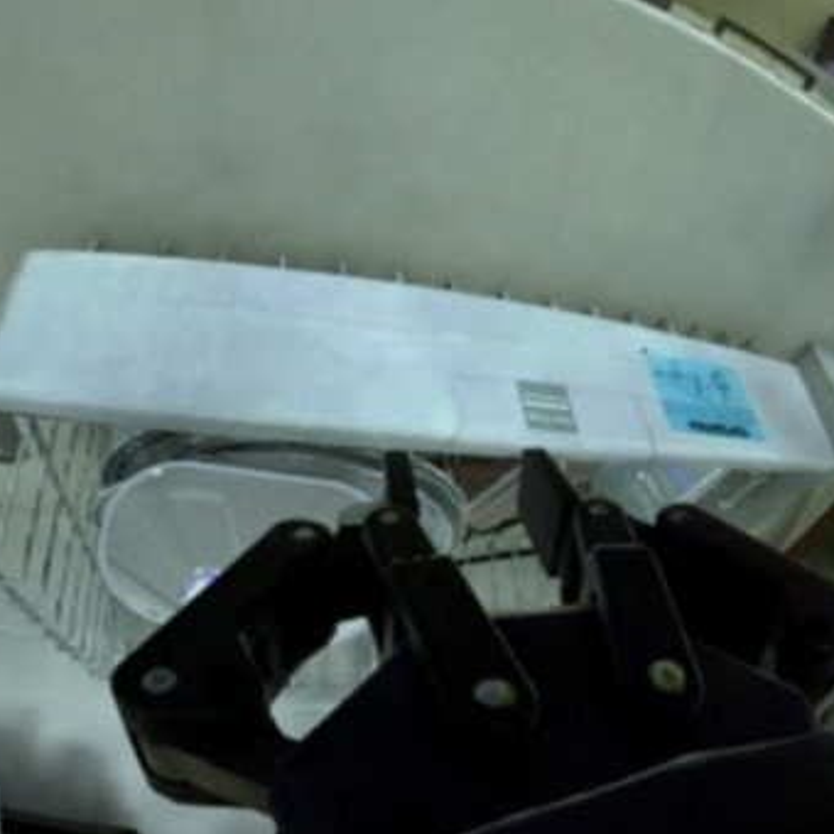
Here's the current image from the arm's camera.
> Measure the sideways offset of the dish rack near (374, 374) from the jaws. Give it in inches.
left: 1.0
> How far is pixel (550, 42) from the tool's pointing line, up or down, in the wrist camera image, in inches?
up: 6.4
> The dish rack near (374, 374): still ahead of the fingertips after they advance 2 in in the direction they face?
Yes
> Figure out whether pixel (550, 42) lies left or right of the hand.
right
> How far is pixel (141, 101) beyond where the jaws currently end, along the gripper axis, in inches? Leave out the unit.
5.0
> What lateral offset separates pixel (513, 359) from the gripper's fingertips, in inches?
right: 2.0
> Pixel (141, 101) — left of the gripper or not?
Yes
